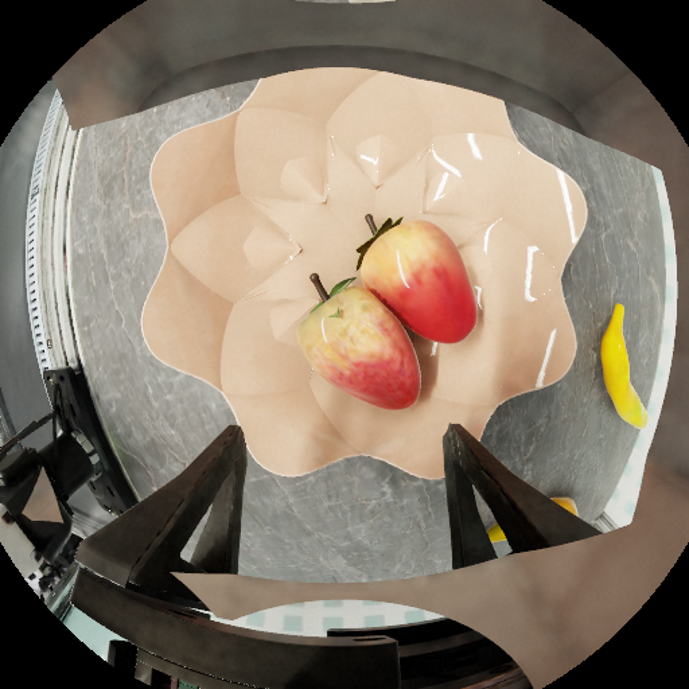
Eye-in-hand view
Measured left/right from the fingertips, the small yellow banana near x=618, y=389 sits 28 centimeters to the right.
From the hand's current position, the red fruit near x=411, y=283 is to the right.
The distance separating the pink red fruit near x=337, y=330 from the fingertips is 5 centimeters.
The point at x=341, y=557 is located 26 centimeters from the end effector's fingertips.
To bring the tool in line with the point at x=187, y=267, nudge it left.
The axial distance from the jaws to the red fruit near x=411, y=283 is 5 centimeters.
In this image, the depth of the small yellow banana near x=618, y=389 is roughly 17 centimeters.
